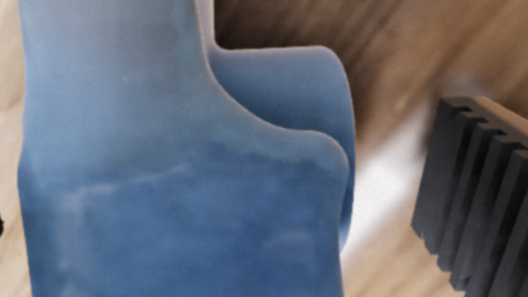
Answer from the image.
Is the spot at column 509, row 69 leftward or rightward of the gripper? right
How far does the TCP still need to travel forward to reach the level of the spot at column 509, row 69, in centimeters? 1.7cm
